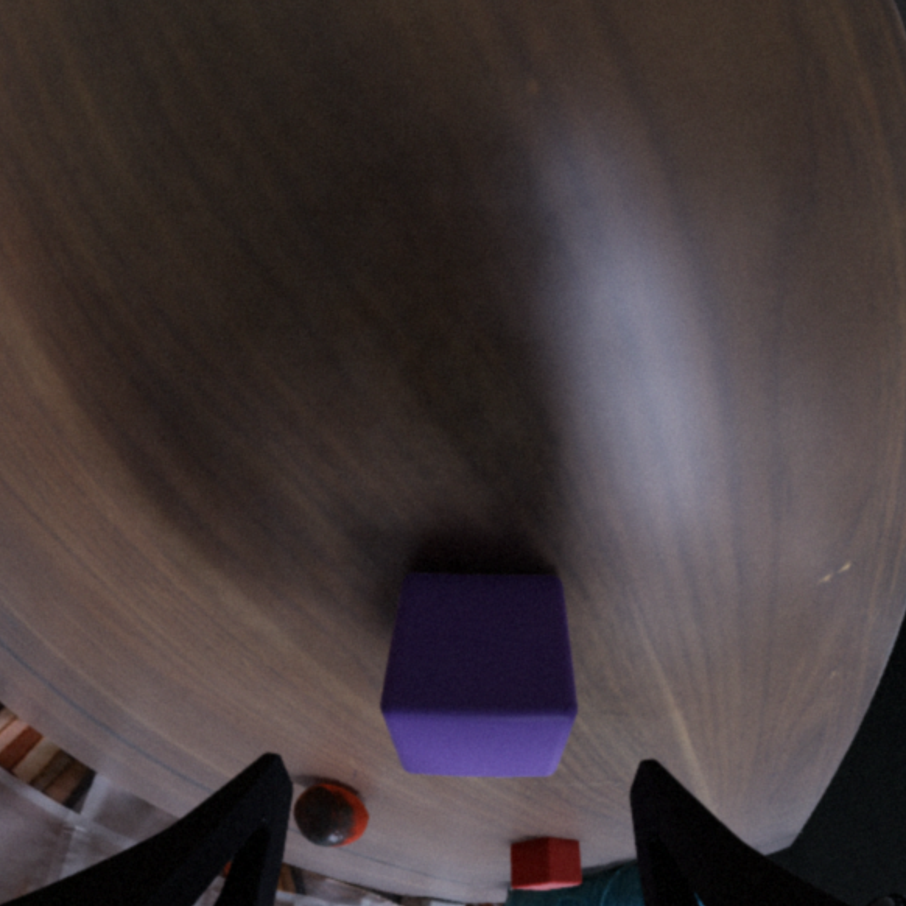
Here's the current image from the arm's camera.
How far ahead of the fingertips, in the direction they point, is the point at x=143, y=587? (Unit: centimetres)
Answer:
roughly 5.5 cm
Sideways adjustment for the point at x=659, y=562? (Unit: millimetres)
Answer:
52 mm to the right
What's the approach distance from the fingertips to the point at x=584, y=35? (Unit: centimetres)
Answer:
roughly 1.4 cm
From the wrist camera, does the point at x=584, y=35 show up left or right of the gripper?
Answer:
right
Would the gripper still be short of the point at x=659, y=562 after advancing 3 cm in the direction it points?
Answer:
yes
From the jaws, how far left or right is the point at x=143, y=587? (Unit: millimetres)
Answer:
112 mm to the left
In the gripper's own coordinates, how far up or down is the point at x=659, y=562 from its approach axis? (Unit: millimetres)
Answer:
28 mm up
